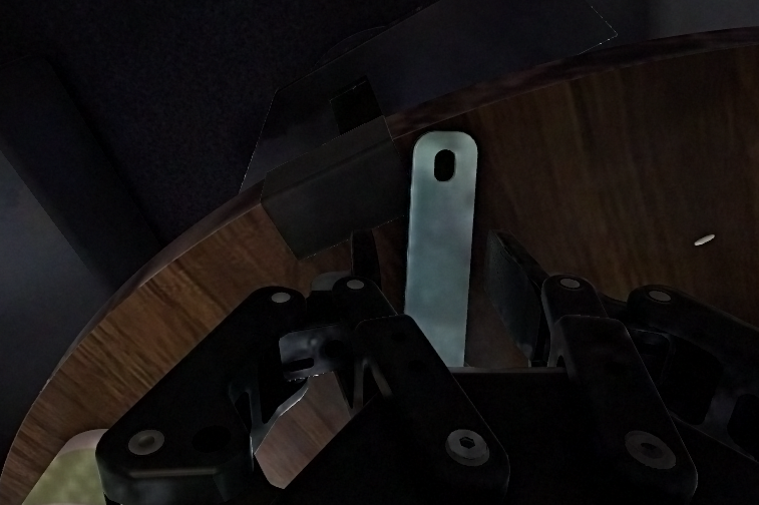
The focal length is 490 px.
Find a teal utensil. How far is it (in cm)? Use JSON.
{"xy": [450, 227], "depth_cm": 16.7}
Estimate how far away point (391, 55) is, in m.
0.559
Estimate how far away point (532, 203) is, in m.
0.178
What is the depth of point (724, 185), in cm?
17.5
